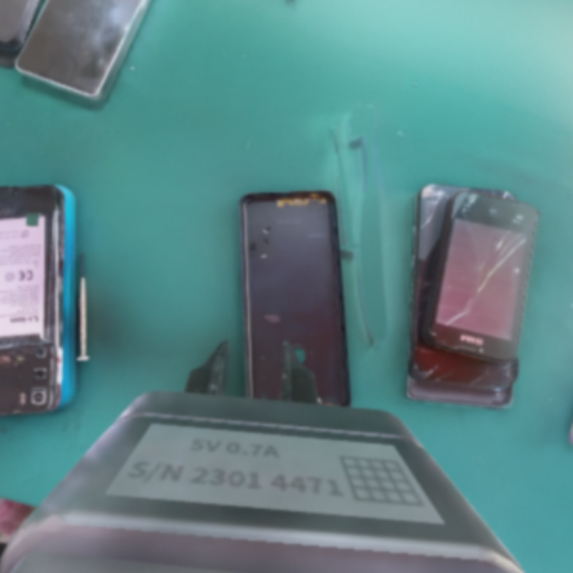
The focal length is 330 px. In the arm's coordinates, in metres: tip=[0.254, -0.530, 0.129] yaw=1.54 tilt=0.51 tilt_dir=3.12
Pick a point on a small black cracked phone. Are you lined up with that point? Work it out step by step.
Small black cracked phone: at (478, 307)
Where the gripper would land: (261, 335)
Error right in the image: about 0.152 m
Error up in the image: about 0.022 m
Image right, in the arm's axes = (cos(yaw), sin(yaw)) = (cos(1.54), sin(1.54)) = (0.031, 1.000)
Image up, in the arm's axes = (-sin(yaw), cos(yaw)) = (-1.000, 0.031)
Move = error right * image right + error up * image up = 0.152 * (0.031, 1.000) + 0.022 * (-1.000, 0.031) = (-0.017, 0.153) m
Target = tip + move = (0.254, -0.530) + (-0.017, 0.153) = (0.237, -0.377) m
Distance to move = sqrt((-0.017)^2 + 0.153^2) = 0.154 m
Lined up (within 0.02 m)? 0.154 >= 0.02, so no
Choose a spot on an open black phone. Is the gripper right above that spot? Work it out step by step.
Open black phone: at (20, 278)
Where the gripper would land: (261, 335)
Error right in the image: about -0.174 m
Error up in the image: about 0.043 m
Image right, in the arm's axes = (cos(yaw), sin(yaw)) = (cos(1.54), sin(1.54)) = (0.031, 1.000)
Image up, in the arm's axes = (-sin(yaw), cos(yaw)) = (-1.000, 0.031)
Move = error right * image right + error up * image up = -0.174 * (0.031, 1.000) + 0.043 * (-1.000, 0.031) = (-0.048, -0.173) m
Target = tip + move = (0.254, -0.530) + (-0.048, -0.173) = (0.206, -0.703) m
Distance to move = sqrt((-0.048)^2 + (-0.173)^2) = 0.180 m
Lined up (within 0.02 m)? 0.180 >= 0.02, so no
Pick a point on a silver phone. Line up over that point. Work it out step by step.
Silver phone: at (94, 36)
Where the gripper would land: (261, 335)
Error right in the image: about -0.139 m
Error up in the image: about 0.244 m
Image right, in the arm's axes = (cos(yaw), sin(yaw)) = (cos(1.54), sin(1.54)) = (0.031, 1.000)
Image up, in the arm's axes = (-sin(yaw), cos(yaw)) = (-1.000, 0.031)
Move = error right * image right + error up * image up = -0.139 * (0.031, 1.000) + 0.244 * (-1.000, 0.031) = (-0.248, -0.131) m
Target = tip + move = (0.254, -0.530) + (-0.248, -0.131) = (0.006, -0.661) m
Distance to move = sqrt((-0.248)^2 + (-0.131)^2) = 0.280 m
Lined up already (within 0.02 m)? 0.280 >= 0.02, so no
